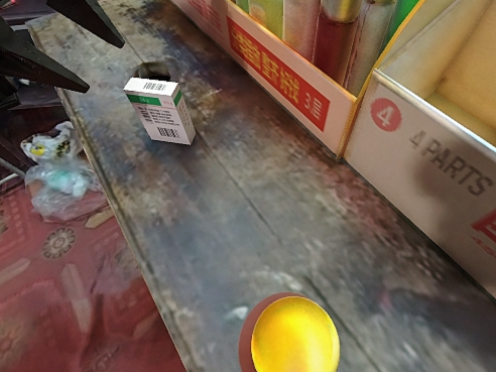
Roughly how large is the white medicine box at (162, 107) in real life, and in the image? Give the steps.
Physical span ~ 8.4 cm
Edge pixels: (146, 78), (183, 144)
Span in the image = sqrt((183 - 146)**2 + (144 - 78)**2) = 76 px
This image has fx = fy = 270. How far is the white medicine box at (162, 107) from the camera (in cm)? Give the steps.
Distance = focal length * physical span / span in the image = 270 * 8.4 / 76 = 29.8 cm
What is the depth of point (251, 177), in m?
0.316
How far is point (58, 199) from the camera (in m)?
1.091
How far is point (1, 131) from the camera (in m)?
1.437
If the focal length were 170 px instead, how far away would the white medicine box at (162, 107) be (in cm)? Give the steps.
Distance = focal length * physical span / span in the image = 170 * 8.4 / 76 = 18.8 cm
